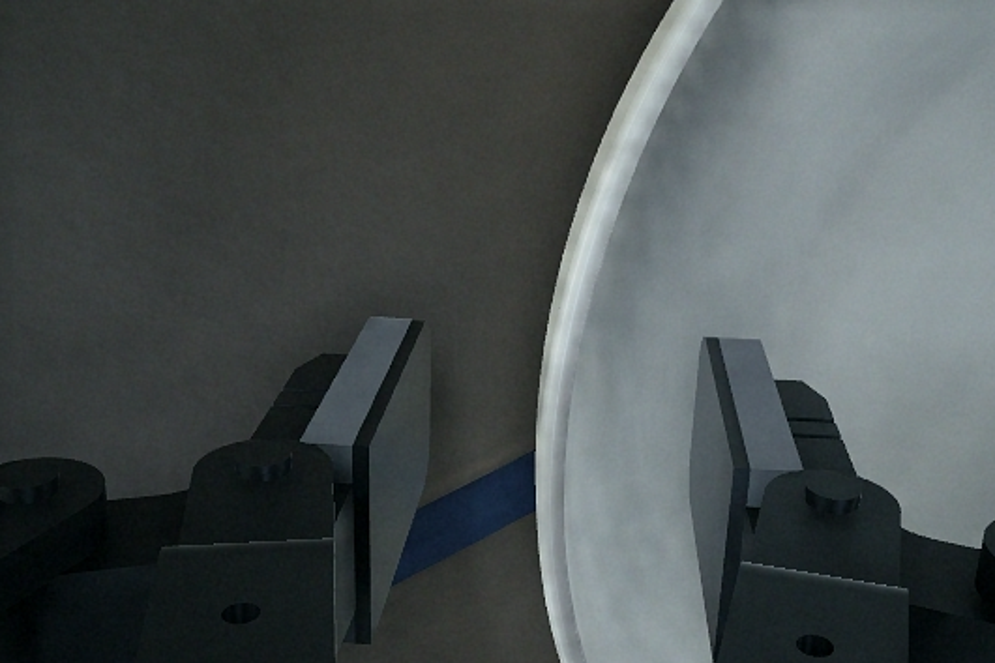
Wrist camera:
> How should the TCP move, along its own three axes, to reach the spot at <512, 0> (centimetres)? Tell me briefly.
You'd move 0.7cm to the left, 4.5cm up and 2.8cm forward.
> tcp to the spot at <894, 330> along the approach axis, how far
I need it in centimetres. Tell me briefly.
Roughly 5.4cm ahead of the tips.
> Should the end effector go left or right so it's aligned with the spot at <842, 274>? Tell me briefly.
The answer is right.
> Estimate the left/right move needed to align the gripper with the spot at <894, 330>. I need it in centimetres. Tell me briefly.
Roughly 5.1cm to the right for the spot at <894, 330>.
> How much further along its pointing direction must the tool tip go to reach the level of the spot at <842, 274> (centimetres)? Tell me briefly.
About 4.8cm.
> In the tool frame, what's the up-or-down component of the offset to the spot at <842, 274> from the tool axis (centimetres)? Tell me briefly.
I'd say 0.2cm up.
